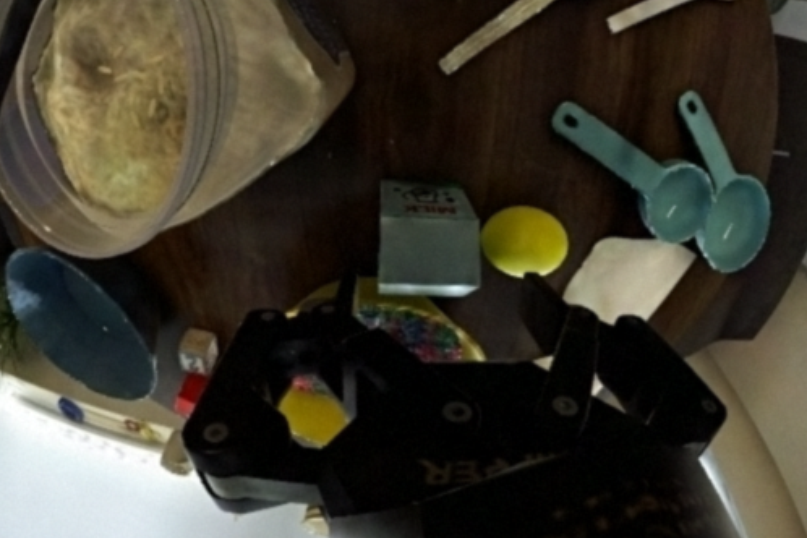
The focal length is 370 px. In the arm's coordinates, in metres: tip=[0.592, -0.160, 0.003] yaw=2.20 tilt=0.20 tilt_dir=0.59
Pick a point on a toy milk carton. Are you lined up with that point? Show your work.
Toy milk carton: at (418, 217)
Going straight down, the gripper lands at: (437, 265)
Offset right in the image ~ -0.010 m
Offset up in the image ~ 0.017 m
Image right, in the arm's axes = (cos(yaw), sin(yaw)) = (cos(2.20), sin(2.20)) = (-0.589, 0.808)
Image up, in the arm's axes = (-sin(yaw), cos(yaw)) = (-0.808, -0.589)
Move = offset right * image right + offset up * image up = -0.010 * (-0.589, 0.808) + 0.017 * (-0.808, -0.589) = (-0.008, -0.018) m
Target = tip + move = (0.592, -0.160) + (-0.008, -0.018) = (0.584, -0.178) m
Length of the move = sqrt((-0.008)**2 + (-0.018)**2) = 0.01970 m
Lined up (within 0.02 m)? 0.01970 < 0.02, so yes
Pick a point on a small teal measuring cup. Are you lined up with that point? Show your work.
Small teal measuring cup: at (678, 198)
Going straight down, the gripper lands at: (437, 265)
Offset right in the image ~ 0.200 m
Offset up in the image ~ 0.033 m
Image right, in the arm's axes = (cos(yaw), sin(yaw)) = (cos(2.20), sin(2.20)) = (-0.589, 0.808)
Image up, in the arm's axes = (-sin(yaw), cos(yaw)) = (-0.808, -0.589)
Move = offset right * image right + offset up * image up = 0.200 * (-0.589, 0.808) + 0.033 * (-0.808, -0.589) = (-0.144, 0.142) m
Target = tip + move = (0.592, -0.160) + (-0.144, 0.142) = (0.448, -0.018) m
Length of the move = sqrt((-0.144)**2 + 0.142**2) = 0.202 m
Lined up (within 0.02 m)? 0.202 >= 0.02, so no
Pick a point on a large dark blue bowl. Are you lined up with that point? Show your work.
Large dark blue bowl: at (78, 313)
Going straight down, the gripper lands at: (437, 265)
Offset right in the image ~ -0.344 m
Offset up in the image ~ -0.119 m
Image right, in the arm's axes = (cos(yaw), sin(yaw)) = (cos(2.20), sin(2.20)) = (-0.589, 0.808)
Image up, in the arm's axes = (-sin(yaw), cos(yaw)) = (-0.808, -0.589)
Move = offset right * image right + offset up * image up = -0.344 * (-0.589, 0.808) + (-0.119) * (-0.808, -0.589) = (0.299, -0.208) m
Target = tip + move = (0.592, -0.160) + (0.299, -0.208) = (0.891, -0.368) m
Length of the move = sqrt(0.299**2 + (-0.208)**2) = 0.364 m
Lined up (within 0.02 m)? 0.364 >= 0.02, so no
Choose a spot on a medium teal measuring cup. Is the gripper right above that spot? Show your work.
Medium teal measuring cup: at (738, 198)
Going straight down, the gripper lands at: (437, 265)
Offset right in the image ~ 0.277 m
Offset up in the image ~ 0.047 m
Image right, in the arm's axes = (cos(yaw), sin(yaw)) = (cos(2.20), sin(2.20)) = (-0.589, 0.808)
Image up, in the arm's axes = (-sin(yaw), cos(yaw)) = (-0.808, -0.589)
Move = offset right * image right + offset up * image up = 0.277 * (-0.589, 0.808) + 0.047 * (-0.808, -0.589) = (-0.201, 0.196) m
Target = tip + move = (0.592, -0.160) + (-0.201, 0.196) = (0.391, 0.036) m
Length of the move = sqrt((-0.201)**2 + 0.196**2) = 0.281 m
Lined up (within 0.02 m)? 0.281 >= 0.02, so no
